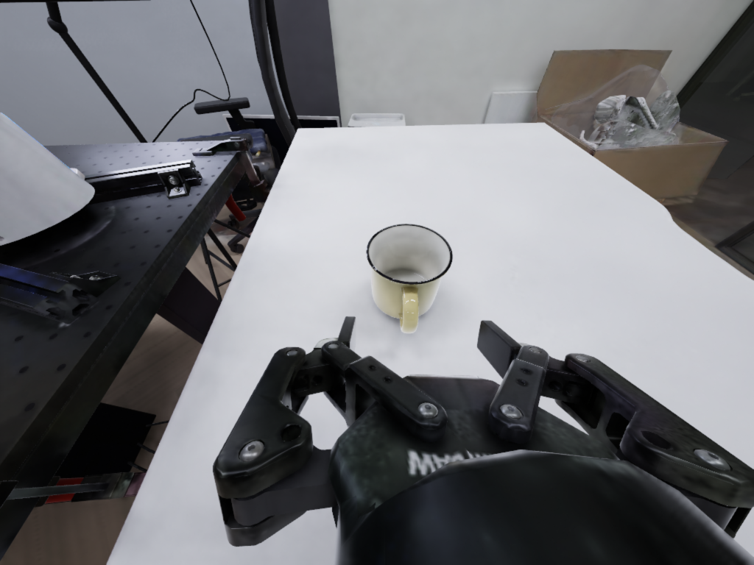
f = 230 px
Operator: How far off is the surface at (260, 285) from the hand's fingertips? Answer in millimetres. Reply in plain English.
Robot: That's about 260 mm.
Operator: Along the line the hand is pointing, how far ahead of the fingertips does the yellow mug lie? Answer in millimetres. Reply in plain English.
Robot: 172 mm more.
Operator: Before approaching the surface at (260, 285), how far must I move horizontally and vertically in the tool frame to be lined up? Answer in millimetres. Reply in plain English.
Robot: Move the gripper 200 mm left and 16 mm down.
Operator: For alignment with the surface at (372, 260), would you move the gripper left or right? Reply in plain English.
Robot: Pretty sure it's left.
